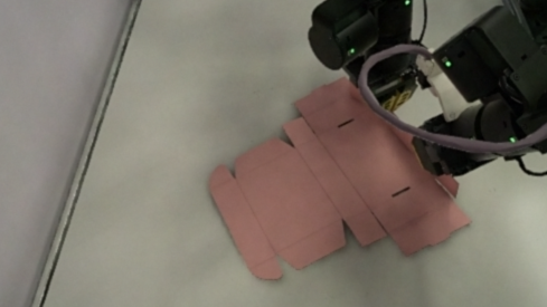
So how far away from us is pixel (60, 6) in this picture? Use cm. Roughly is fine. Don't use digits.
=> Eighty-seven centimetres
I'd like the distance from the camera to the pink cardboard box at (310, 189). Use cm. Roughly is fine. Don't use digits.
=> Seventy centimetres
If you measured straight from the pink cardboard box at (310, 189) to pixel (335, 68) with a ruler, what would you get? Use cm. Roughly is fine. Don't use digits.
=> Nineteen centimetres
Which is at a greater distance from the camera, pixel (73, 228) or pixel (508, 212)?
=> Pixel (73, 228)
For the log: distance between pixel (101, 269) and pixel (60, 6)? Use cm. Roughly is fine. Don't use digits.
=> Forty-seven centimetres
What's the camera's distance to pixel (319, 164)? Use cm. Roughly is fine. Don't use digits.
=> Seventy-three centimetres
